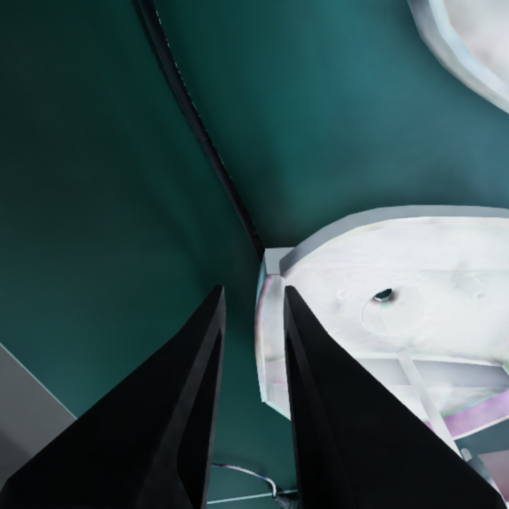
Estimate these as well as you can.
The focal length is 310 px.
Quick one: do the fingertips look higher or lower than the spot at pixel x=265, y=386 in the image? higher
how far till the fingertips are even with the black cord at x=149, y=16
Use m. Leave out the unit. 0.028
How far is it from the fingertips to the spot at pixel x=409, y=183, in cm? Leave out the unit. 7.0
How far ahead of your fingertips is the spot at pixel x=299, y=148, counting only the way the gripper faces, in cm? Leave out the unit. 2.9
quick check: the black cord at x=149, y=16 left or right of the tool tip left
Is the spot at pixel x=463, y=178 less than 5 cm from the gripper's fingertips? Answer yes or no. no
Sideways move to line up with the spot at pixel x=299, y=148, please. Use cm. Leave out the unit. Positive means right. 1.5
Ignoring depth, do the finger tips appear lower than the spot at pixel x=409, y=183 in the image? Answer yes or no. yes
